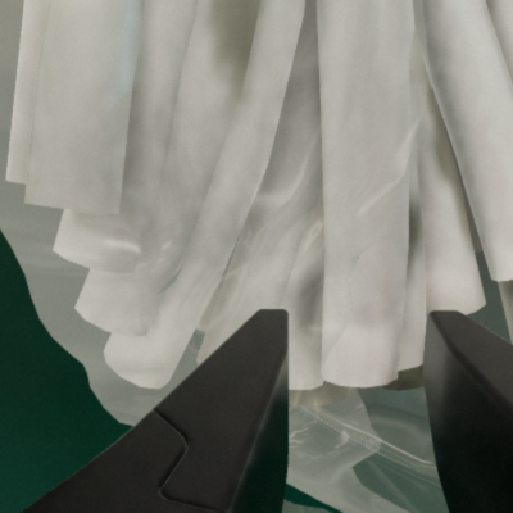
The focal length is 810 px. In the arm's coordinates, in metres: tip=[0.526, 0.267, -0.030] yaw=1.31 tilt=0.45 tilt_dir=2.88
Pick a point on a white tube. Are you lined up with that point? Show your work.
White tube: pixel (380, 275)
Where the gripper would land: (351, 341)
Offset right in the image ≈ 0.004 m
Offset up in the image ≈ 0.009 m
Image right, in the arm's axes = (cos(yaw), sin(yaw)) = (cos(1.31), sin(1.31)) = (0.258, 0.966)
Image up, in the arm's axes = (-sin(yaw), cos(yaw)) = (-0.966, 0.258)
Move = offset right × image right + offset up × image up = 0.004 × (0.258, 0.966) + 0.009 × (-0.966, 0.258) = (-0.008, 0.006) m
Goal = tip + move = (0.526, 0.267) + (-0.008, 0.006) = (0.518, 0.273) m
Distance to move = √((-0.008)² + 0.006²) = 0.010 m
Lined up (within 0.02 m)? 0.010 < 0.02, so yes
